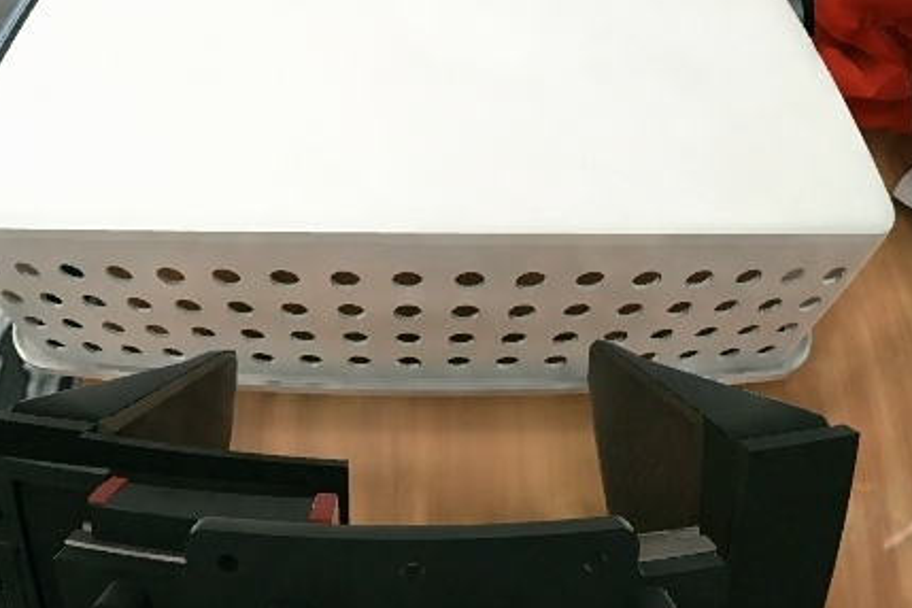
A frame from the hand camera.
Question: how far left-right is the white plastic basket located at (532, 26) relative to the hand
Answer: Right by 3.5 cm

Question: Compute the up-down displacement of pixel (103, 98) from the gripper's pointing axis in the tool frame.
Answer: Up by 8.0 cm

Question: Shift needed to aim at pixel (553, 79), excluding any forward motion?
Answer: Right by 3.8 cm, up by 8.4 cm

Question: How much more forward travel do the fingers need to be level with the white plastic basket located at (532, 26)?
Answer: 2.0 cm

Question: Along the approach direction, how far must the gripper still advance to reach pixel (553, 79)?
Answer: 0.7 cm

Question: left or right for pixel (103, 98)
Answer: Left

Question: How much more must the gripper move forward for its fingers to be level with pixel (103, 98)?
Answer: 0.7 cm

